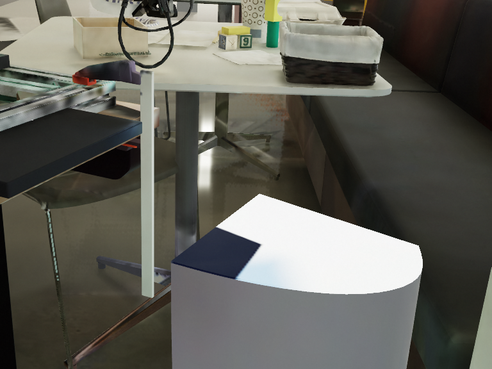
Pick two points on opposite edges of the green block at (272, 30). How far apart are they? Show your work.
Physical size ≈ 5.9 cm
Opposite edges: (271, 47), (273, 21)
Size in the image = √((273 − 271)² + (47 − 21)²) = 26 px
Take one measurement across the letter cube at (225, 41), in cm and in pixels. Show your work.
Physical size ≈ 4.3 cm
Opposite edges: (218, 41), (236, 42)
Size in the image = √((236 − 218)² + (42 − 41)²) = 18 px
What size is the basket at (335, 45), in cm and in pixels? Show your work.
Physical size ≈ 17.8 cm
Opposite edges: (280, 51), (379, 57)
Size in the image = √((379 − 280)² + (57 − 51)²) = 99 px
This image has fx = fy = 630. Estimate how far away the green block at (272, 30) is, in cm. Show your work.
Depth = focal length × physical size ÷ size in the image = 630 × 5.9 ÷ 26 = 143.0 cm
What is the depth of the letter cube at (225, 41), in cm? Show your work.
Depth = focal length × physical size ÷ size in the image = 630 × 4.3 ÷ 18 = 150.5 cm
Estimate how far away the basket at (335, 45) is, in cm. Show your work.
Depth = focal length × physical size ÷ size in the image = 630 × 17.8 ÷ 99 = 113.3 cm
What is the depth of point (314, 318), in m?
0.620
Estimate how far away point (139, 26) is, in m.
1.333
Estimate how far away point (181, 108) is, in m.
1.488
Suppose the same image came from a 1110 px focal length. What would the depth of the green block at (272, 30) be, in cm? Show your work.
Depth = focal length × physical size ÷ size in the image = 1110 × 5.9 ÷ 26 = 251.9 cm
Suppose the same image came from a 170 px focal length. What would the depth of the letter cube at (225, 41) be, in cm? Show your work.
Depth = focal length × physical size ÷ size in the image = 170 × 4.3 ÷ 18 = 40.6 cm
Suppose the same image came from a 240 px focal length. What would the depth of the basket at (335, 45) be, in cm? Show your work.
Depth = focal length × physical size ÷ size in the image = 240 × 17.8 ÷ 99 = 43.2 cm
